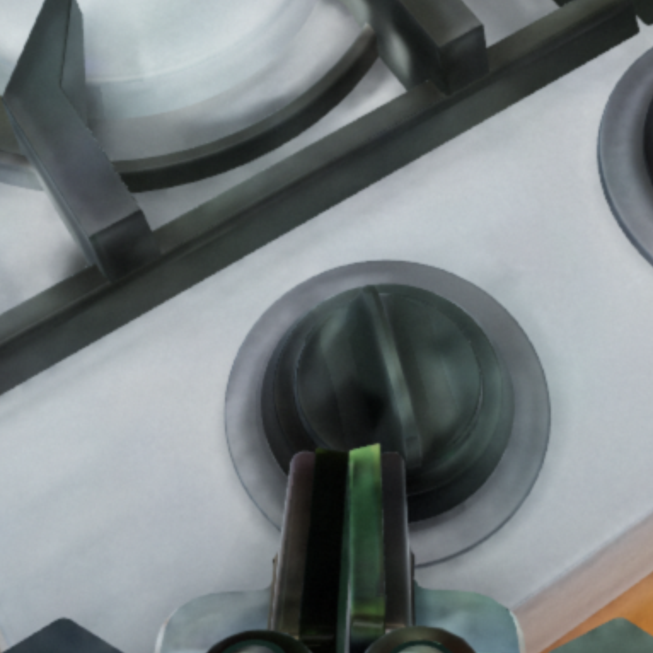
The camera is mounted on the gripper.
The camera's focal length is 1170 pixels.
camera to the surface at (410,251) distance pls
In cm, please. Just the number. 19.3
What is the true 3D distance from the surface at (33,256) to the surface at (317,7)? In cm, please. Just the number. 7.0
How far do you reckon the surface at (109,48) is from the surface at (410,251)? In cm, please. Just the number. 6.4
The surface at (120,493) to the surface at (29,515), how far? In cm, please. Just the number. 1.4
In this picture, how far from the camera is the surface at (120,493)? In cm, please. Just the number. 17.8
